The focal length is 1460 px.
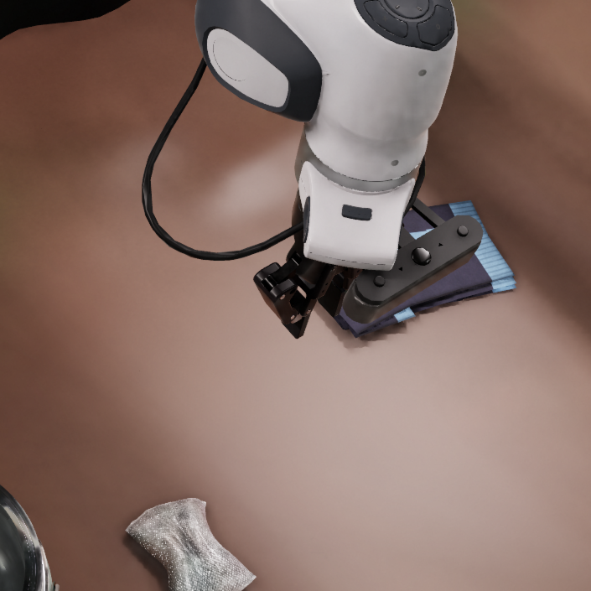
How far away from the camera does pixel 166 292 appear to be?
1.684 meters

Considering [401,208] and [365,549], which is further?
[365,549]

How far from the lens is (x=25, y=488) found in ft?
4.917

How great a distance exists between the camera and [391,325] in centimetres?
171.1

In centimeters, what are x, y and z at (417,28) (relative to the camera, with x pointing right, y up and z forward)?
(7.7, 16.8, 92.5)

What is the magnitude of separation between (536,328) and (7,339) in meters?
0.619

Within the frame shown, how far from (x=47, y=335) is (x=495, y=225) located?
0.584 metres

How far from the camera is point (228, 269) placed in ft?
5.645

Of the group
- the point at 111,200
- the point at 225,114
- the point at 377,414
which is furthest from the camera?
the point at 225,114

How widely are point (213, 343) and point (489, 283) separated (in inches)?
13.82

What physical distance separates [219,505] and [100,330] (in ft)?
0.830

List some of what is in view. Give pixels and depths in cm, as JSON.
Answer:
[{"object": "silver sponge", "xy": [188, 563], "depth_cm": 144.2}]

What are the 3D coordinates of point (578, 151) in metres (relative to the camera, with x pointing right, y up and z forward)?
(0.373, 0.190, 1.944)

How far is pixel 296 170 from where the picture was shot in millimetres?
1060

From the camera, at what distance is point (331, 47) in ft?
3.102

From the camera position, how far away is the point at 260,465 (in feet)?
5.131

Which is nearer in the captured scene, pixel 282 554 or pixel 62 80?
pixel 282 554

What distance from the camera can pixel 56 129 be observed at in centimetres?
180.9
